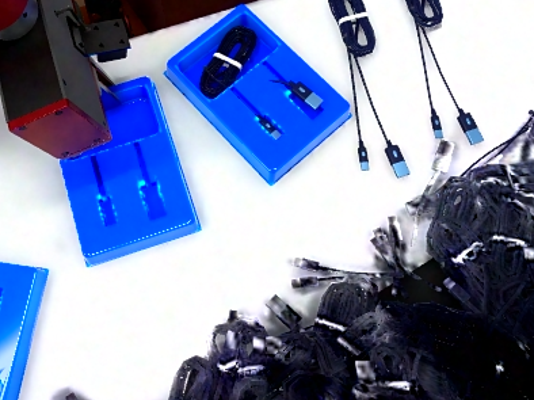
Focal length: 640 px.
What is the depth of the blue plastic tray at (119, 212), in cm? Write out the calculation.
True size ≈ 9.7 cm
Edges: (66, 187), (177, 151)
Size in the image = √((177 - 66)² + (187 - 151)²) = 117 px
Depth = focal length × true size / size in the image = 640 × 9.7 / 117 = 53.1 cm
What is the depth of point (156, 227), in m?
0.516
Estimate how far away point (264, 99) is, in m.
0.556
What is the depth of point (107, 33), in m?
0.488
